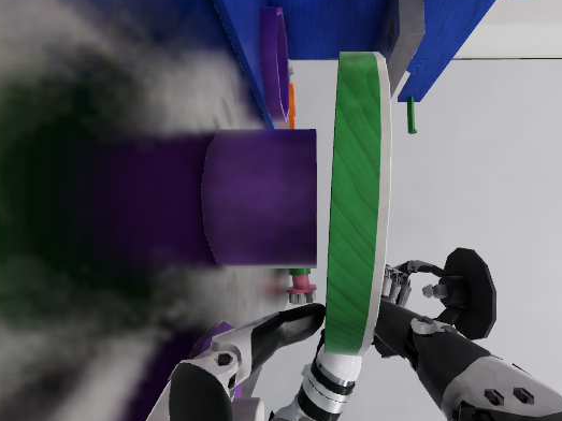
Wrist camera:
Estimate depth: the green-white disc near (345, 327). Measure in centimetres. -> 8.1 centimetres
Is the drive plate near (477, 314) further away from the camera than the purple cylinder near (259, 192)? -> yep
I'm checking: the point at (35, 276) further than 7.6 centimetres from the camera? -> nope
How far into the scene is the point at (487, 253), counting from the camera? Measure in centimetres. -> 74.6 centimetres
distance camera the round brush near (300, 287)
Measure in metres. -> 0.375 metres
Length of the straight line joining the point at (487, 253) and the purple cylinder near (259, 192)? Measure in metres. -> 0.945 metres
